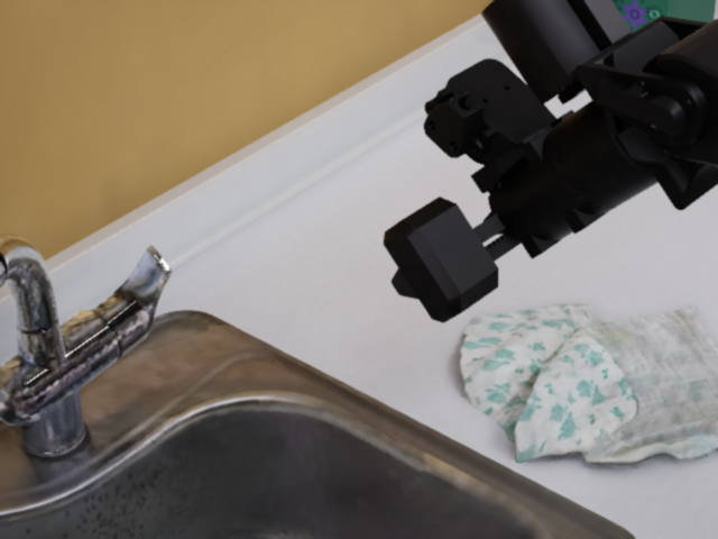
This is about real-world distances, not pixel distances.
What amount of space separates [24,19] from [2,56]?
0.110ft

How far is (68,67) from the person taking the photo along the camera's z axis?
1.266 meters

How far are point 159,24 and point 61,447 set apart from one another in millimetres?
373

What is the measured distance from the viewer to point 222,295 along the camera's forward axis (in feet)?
4.530

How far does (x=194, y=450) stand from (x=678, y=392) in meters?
0.394

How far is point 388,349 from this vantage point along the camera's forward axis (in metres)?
1.308

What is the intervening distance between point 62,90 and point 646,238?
21.63 inches

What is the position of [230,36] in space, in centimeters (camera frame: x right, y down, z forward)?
(-11.6, -21.1, 140.2)

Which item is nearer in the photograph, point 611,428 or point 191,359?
point 611,428

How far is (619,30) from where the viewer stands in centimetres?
81.5

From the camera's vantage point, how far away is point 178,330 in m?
1.342

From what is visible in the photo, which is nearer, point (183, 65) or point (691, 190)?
point (691, 190)

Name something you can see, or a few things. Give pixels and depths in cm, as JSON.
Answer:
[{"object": "white towel", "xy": [554, 389], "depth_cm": 119.9}, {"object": "silver faucet", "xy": [79, 354], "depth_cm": 119.3}]

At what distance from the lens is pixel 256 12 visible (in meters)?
1.417

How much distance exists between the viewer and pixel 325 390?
1.271 metres

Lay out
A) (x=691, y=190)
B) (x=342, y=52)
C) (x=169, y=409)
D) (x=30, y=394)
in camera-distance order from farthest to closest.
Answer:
(x=342, y=52), (x=169, y=409), (x=30, y=394), (x=691, y=190)

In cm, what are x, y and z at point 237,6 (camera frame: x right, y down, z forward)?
(-11.0, -23.7, 139.4)

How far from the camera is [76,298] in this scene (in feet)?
4.414
